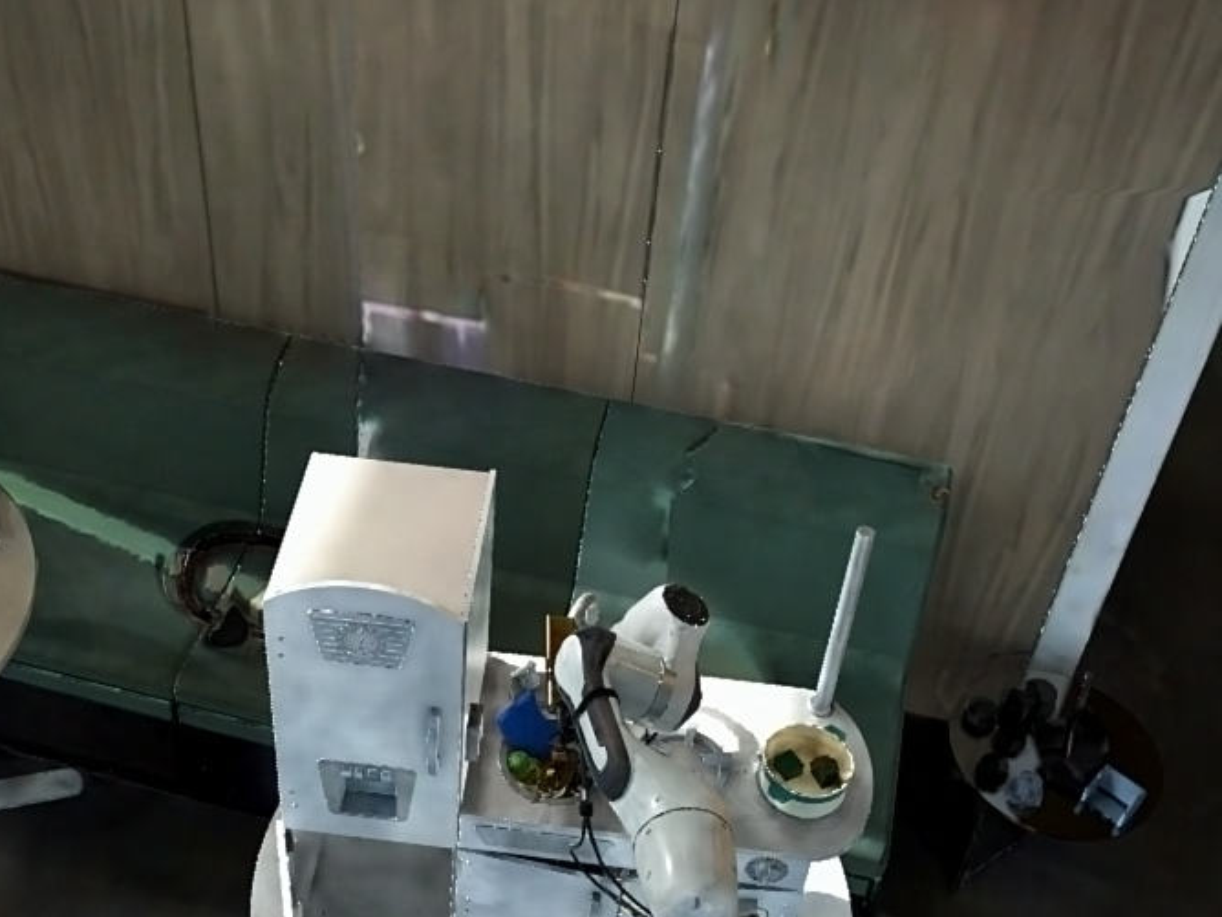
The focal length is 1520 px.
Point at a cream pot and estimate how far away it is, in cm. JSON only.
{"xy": [811, 745], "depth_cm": 217.2}
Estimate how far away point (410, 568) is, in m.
1.941
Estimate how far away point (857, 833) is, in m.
2.116
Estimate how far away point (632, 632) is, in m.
1.913
